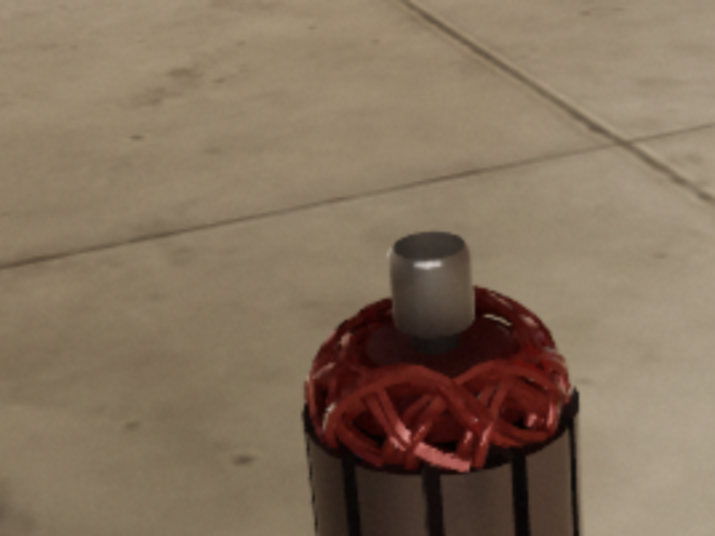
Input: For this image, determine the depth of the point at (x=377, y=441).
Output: The distance between the lens and the point at (x=377, y=441) is 24.1 centimeters.
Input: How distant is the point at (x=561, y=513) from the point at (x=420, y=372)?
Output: Measured point to point, the point at (x=420, y=372) and the point at (x=561, y=513) are 3.1 centimeters apart.
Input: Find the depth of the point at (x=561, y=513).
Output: Along the camera's viewing axis, the point at (x=561, y=513) is 24.7 centimeters out.
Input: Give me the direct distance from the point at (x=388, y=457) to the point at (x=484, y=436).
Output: Measured in 3D, the distance from the point at (x=388, y=457) to the point at (x=484, y=436) is 1.4 centimeters.
